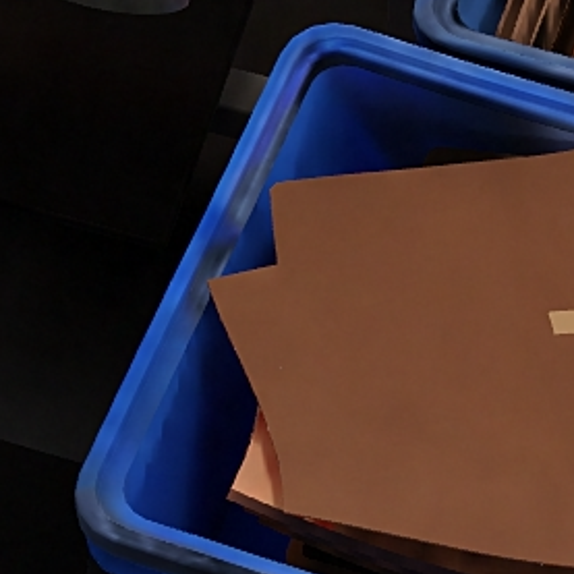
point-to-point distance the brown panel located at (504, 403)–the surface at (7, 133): 0.9 meters
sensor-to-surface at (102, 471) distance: 2.3 meters
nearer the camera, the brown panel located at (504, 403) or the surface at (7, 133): The brown panel located at (504, 403)
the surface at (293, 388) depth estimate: 2.3 meters
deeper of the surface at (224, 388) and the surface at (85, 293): The surface at (85, 293)
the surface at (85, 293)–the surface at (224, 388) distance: 0.8 meters
